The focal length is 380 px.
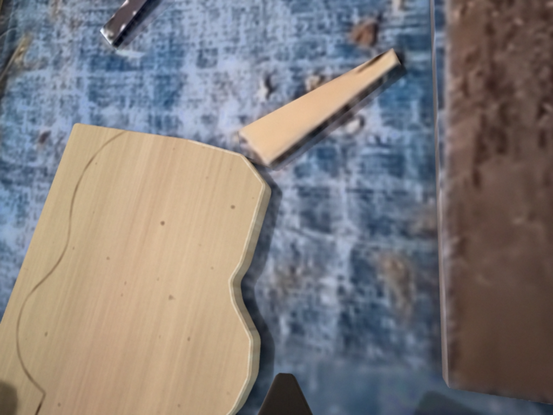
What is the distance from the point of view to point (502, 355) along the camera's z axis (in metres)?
0.126

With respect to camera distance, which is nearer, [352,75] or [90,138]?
[352,75]

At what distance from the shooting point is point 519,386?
12.2cm

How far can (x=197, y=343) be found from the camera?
0.169m

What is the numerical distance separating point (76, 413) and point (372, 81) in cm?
21.0

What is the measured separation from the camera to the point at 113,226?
199mm

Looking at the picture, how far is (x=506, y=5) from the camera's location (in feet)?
0.506

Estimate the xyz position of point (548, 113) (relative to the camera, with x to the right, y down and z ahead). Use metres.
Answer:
(0.100, -0.034, 0.139)

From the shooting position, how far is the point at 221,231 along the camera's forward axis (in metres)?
0.179

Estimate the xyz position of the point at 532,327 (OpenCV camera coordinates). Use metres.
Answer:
(0.084, 0.040, 0.125)

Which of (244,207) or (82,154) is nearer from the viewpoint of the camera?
(244,207)

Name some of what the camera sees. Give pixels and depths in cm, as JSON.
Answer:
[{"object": "pale wood chip", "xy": [270, 138], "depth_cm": 19.0}, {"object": "chisel", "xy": [114, 29], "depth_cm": 24.5}]

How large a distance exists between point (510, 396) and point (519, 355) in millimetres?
13

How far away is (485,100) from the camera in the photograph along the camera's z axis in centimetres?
14.7

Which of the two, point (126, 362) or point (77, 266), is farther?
point (77, 266)

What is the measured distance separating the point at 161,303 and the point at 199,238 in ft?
0.116

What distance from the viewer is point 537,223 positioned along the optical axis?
13.2 centimetres

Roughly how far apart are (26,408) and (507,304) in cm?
22.1
